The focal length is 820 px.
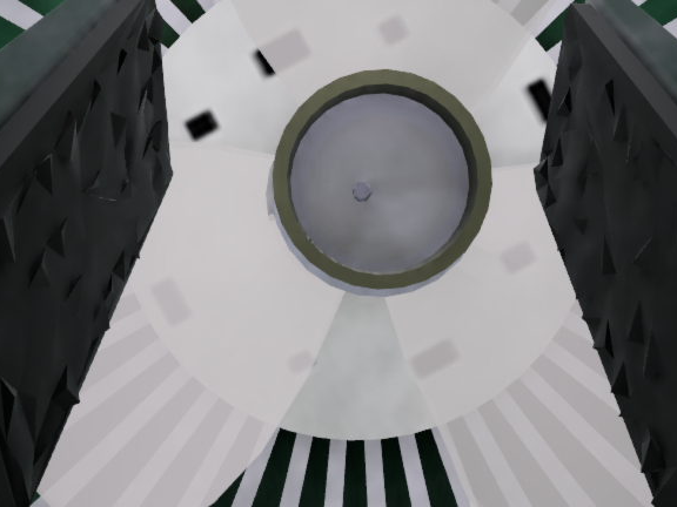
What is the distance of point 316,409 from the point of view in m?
0.15

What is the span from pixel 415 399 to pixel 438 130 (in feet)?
0.18

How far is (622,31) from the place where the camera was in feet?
0.24

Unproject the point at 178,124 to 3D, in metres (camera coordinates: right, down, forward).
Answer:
(-0.029, -0.023, 0.147)

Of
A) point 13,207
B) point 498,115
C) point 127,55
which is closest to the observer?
point 13,207

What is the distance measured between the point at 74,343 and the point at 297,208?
0.180ft

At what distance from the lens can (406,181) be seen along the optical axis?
113mm

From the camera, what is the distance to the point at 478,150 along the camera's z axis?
105 millimetres

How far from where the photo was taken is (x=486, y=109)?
147 millimetres

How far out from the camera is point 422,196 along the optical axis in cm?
11.3

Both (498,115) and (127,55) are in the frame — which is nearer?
(127,55)

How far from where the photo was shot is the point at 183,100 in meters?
0.15

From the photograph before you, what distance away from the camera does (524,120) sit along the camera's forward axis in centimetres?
14.7

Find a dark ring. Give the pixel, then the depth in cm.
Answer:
(396, 81), 10.5 cm

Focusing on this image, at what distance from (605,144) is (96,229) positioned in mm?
43

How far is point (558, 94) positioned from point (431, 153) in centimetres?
3.0

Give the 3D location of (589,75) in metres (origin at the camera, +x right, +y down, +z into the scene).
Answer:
(0.023, -0.016, 0.074)

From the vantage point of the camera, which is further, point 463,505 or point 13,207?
point 463,505
